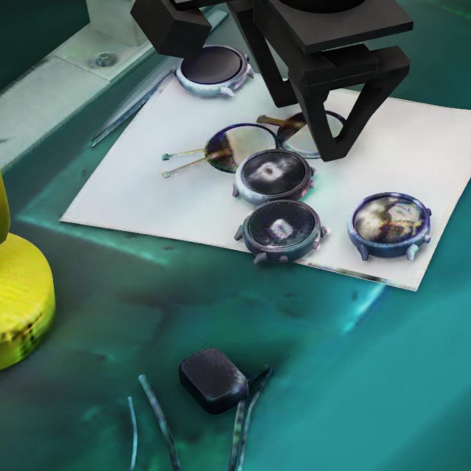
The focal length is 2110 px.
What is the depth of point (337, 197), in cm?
120.7
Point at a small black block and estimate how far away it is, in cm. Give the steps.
Pixel: (201, 373)
Opposite edges: (193, 397), (232, 363)
Span in pixels = sqrt((232 - 193)^2 + (397 - 363)^2) = 52 px
True span: about 2.7 cm
Depth = focal length * true span / span in pixels = 2110 * 2.7 / 52 = 109.6 cm
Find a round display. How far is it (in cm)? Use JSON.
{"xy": [252, 141], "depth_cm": 124.3}
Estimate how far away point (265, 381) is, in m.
1.105
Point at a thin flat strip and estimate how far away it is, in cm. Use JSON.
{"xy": [157, 78], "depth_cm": 129.2}
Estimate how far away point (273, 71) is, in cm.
123.8
